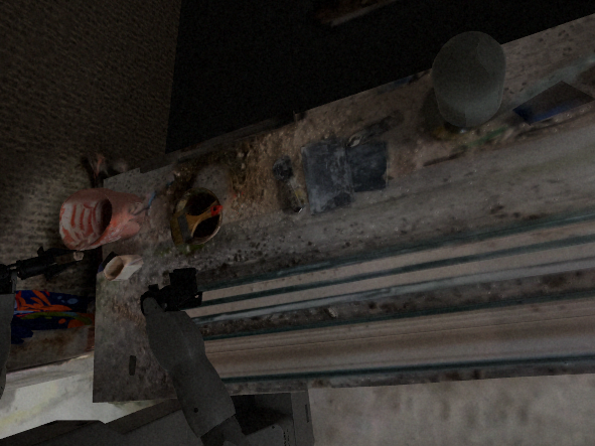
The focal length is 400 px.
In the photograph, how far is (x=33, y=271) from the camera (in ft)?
3.978

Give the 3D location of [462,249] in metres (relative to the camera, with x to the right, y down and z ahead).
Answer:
(0.431, 0.068, 1.057)

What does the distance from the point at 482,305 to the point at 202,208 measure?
92.3 cm

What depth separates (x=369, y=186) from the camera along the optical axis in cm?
118.5

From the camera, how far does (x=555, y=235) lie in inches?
38.48

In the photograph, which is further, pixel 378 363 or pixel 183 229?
pixel 183 229

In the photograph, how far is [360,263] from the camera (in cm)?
116.5

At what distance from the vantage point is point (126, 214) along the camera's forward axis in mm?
1414

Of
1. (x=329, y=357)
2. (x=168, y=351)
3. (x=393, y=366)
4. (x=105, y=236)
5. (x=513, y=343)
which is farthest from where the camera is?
(x=105, y=236)

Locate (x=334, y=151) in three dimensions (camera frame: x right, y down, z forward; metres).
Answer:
(0.114, -0.219, 1.238)

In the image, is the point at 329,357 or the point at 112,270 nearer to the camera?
the point at 329,357

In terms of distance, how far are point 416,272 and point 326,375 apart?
0.393 m

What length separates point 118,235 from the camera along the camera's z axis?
143.3cm

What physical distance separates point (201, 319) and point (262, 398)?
0.673 meters

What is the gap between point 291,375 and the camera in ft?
3.950

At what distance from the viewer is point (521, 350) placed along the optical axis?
974mm

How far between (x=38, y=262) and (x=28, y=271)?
0.037 metres

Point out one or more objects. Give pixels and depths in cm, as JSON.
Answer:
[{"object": "flat blue-grey slab", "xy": [321, 162], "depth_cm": 125.1}, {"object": "long narrow strip", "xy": [267, 293], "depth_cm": 127.5}, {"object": "rounded container", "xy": [475, 81], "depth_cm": 87.7}, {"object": "wide molding strip", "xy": [415, 349], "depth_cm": 107.4}]
